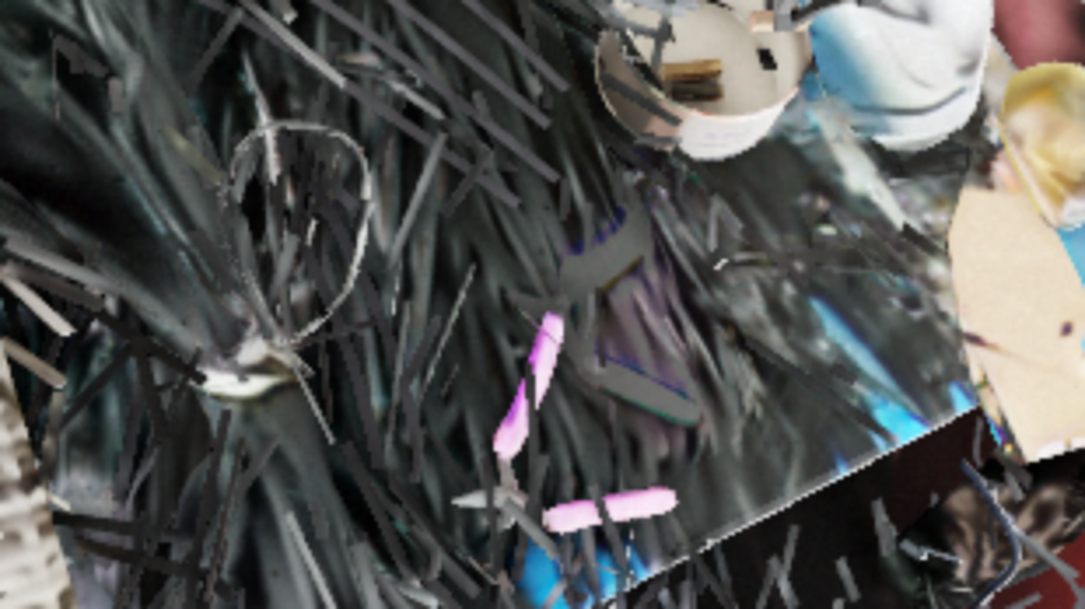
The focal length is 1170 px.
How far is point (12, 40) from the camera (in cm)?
65.2
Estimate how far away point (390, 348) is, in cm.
72.0
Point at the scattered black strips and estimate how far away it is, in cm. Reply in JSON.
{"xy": [1072, 498], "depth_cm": 108.9}
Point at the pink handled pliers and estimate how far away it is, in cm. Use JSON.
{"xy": [516, 421], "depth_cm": 73.1}
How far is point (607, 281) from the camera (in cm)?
80.0
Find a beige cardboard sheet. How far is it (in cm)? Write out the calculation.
Location: (1009, 295)
Edges: (987, 108), (1056, 454)
Size in pixels = sqrt((1056 - 987)^2 + (454 - 108)^2) = 353 px
Real size: about 28.6 cm
Distance from the camera = focal length * real size / size in pixels = 1170 * 28.6 / 353 = 94.8 cm
